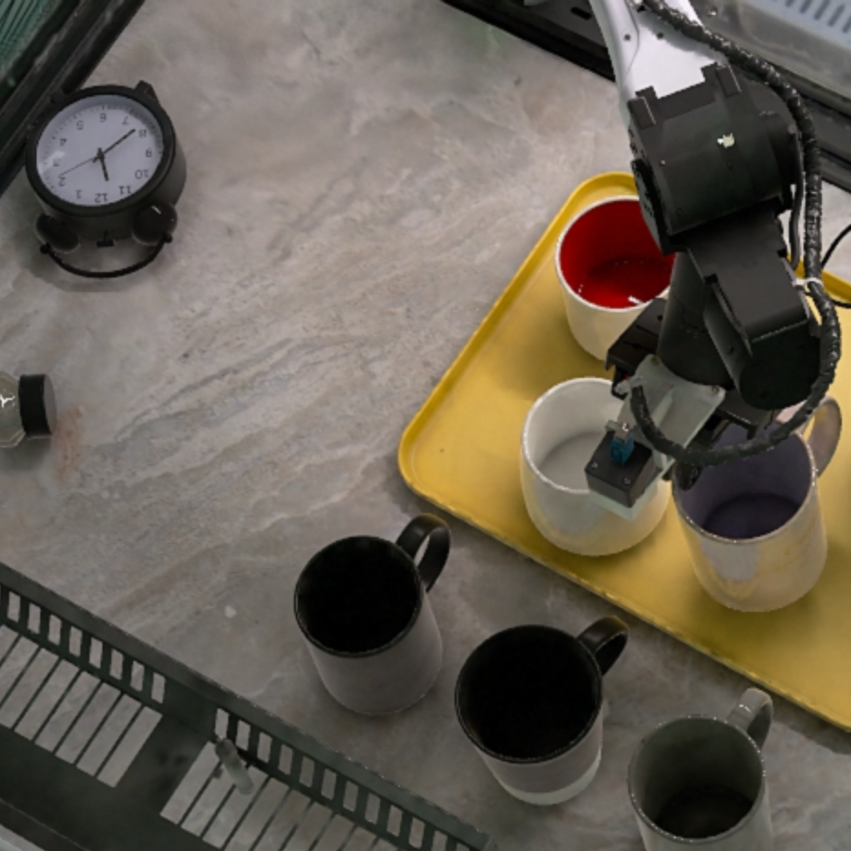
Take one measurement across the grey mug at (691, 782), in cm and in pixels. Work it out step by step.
Real span ≈ 8.1 cm
Edge pixels: (626, 782), (766, 782)
Apparent span = 766 - 626 = 140 px
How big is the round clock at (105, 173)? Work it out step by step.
Real span ≈ 13.4 cm
Edge pixels: (95, 86), (118, 277)
Apparent span = √((118 - 95)² + (277 - 86)²) = 192 px
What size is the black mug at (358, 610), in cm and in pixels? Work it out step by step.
Real span ≈ 8.9 cm
Edge pixels: (294, 605), (434, 616)
Apparent span = √((434 - 294)² + (616 - 605)²) = 140 px
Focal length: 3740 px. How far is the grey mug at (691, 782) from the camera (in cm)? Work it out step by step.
Depth = focal length × real span / apparent span = 3740 × 8.1 / 140 = 216.4 cm
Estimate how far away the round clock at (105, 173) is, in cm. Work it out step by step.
Depth = focal length × real span / apparent span = 3740 × 13.4 / 192 = 261.0 cm
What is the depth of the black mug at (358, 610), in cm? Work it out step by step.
Depth = focal length × real span / apparent span = 3740 × 8.9 / 140 = 237.8 cm
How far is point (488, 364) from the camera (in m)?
2.440
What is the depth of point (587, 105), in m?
2.520
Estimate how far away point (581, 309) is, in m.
2.371
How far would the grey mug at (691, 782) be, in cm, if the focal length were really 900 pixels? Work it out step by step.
Depth = focal length × real span / apparent span = 900 × 8.1 / 140 = 52.1 cm
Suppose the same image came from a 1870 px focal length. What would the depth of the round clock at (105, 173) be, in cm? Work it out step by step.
Depth = focal length × real span / apparent span = 1870 × 13.4 / 192 = 130.5 cm
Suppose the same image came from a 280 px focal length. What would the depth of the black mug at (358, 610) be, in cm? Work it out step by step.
Depth = focal length × real span / apparent span = 280 × 8.9 / 140 = 17.8 cm
